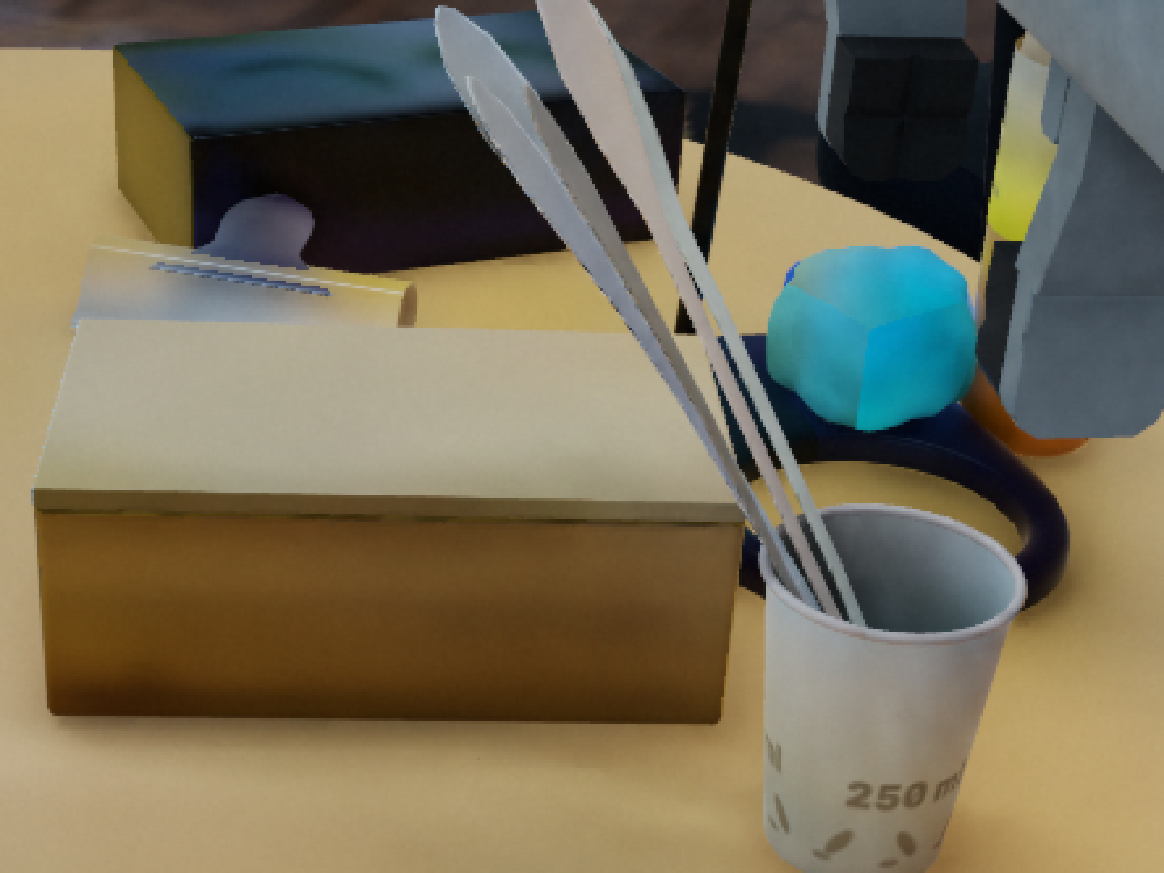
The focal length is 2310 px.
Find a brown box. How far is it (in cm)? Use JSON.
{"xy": [271, 630], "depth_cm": 75.2}
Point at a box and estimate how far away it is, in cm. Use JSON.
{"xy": [410, 405], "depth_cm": 78.4}
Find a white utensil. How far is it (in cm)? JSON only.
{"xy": [567, 22], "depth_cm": 67.6}
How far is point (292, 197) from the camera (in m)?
1.05
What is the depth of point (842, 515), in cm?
71.5
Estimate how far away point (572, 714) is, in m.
0.78
